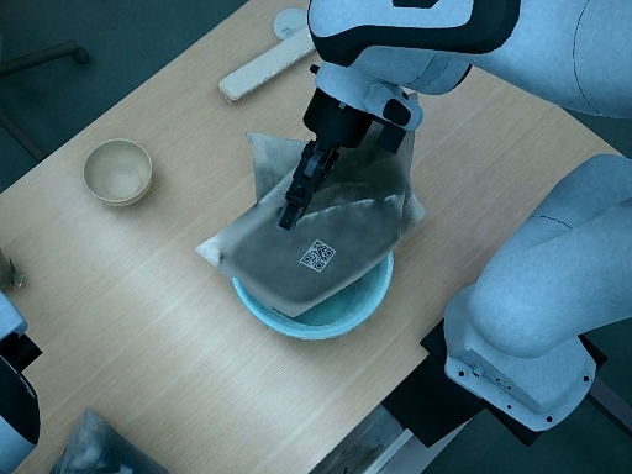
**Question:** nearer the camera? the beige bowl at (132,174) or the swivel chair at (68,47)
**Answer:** beige bowl

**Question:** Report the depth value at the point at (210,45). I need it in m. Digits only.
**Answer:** 1.38

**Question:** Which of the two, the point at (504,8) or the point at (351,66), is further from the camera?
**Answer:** point at (351,66)

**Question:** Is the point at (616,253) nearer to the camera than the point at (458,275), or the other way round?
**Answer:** point at (616,253)

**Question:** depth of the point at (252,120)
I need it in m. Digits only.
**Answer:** 1.34

